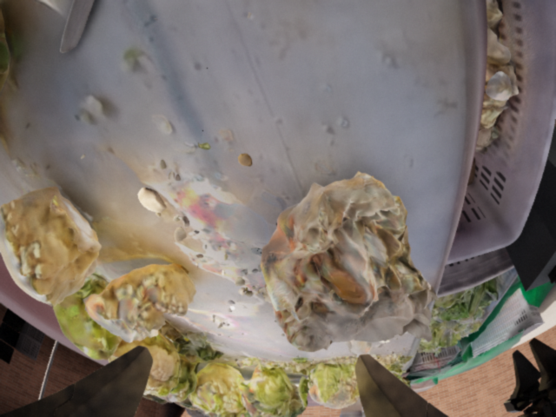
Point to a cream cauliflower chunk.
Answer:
(33,243)

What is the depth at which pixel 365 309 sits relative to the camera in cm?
14.1

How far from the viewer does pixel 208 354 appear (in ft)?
1.683

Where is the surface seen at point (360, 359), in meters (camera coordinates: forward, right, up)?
(0.084, 0.032, -0.058)

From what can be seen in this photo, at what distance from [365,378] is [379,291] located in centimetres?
7.8

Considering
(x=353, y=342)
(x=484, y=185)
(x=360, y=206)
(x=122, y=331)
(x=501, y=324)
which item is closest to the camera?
(x=360, y=206)

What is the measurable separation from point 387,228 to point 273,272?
7.5 centimetres

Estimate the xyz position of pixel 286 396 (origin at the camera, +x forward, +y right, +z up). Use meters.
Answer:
(0.493, 0.019, -0.440)

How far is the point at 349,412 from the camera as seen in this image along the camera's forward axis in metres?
0.664

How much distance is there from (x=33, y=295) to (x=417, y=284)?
312 millimetres

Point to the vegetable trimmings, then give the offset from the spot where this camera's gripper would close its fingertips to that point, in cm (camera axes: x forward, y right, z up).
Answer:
[292, 365], offset (47.5, 4.7, -33.2)

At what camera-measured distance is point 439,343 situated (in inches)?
24.34

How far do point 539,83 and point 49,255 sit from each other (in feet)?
1.747

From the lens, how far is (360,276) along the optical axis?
139mm

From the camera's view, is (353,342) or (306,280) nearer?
(306,280)

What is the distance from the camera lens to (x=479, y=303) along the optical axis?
536 mm

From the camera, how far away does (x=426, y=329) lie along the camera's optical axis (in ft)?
0.427

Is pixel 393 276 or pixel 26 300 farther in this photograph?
pixel 26 300

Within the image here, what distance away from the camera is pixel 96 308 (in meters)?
0.193
